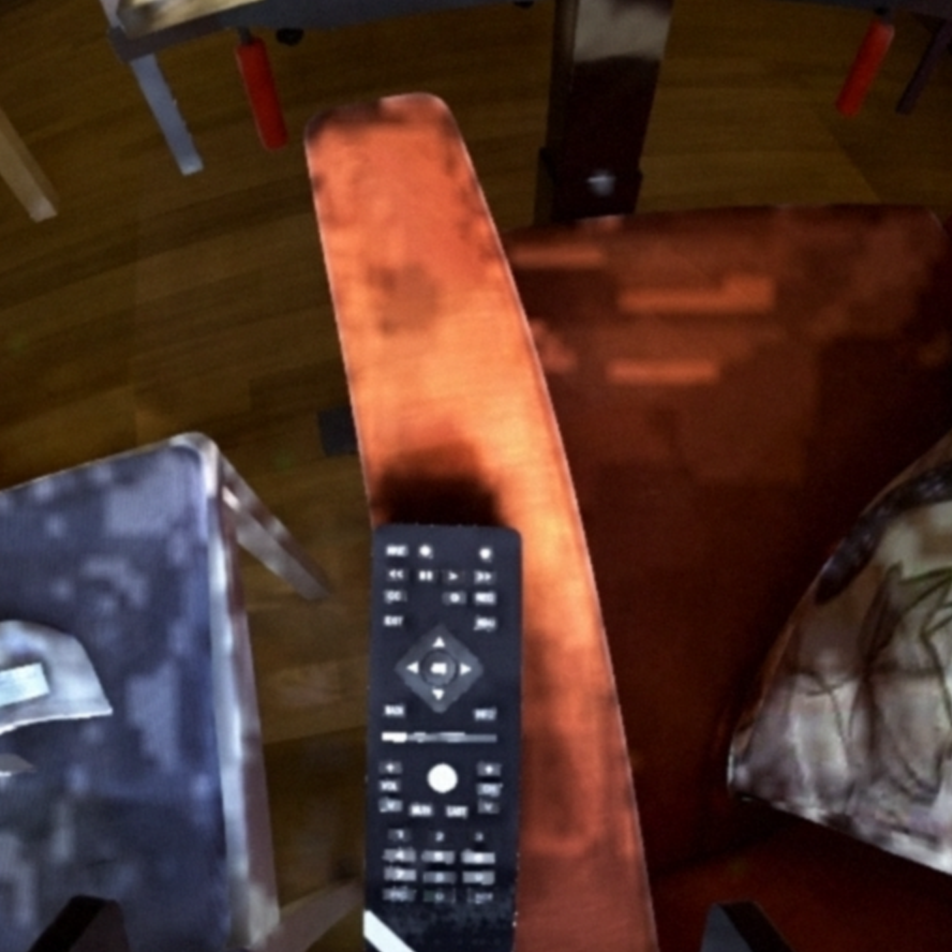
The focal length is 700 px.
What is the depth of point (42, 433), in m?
1.08
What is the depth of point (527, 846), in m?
0.25
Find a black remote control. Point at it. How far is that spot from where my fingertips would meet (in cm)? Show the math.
Where the fingertips would meet: pixel (407, 925), depth ≈ 10.1 cm
Black remote control: pixel (467, 825), depth ≈ 22.9 cm
Ahead = object depth - fingertip depth = 22.9 - 10.1 = 12.8 cm
Right of the fingertips ≈ 1.8 cm
Down from the fingertips ≈ 3.8 cm
Distance = √(ahead² + right² + down²) = √(12.8² + 1.8² + 3.8²) = 13.5 cm
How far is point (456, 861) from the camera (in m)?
0.23
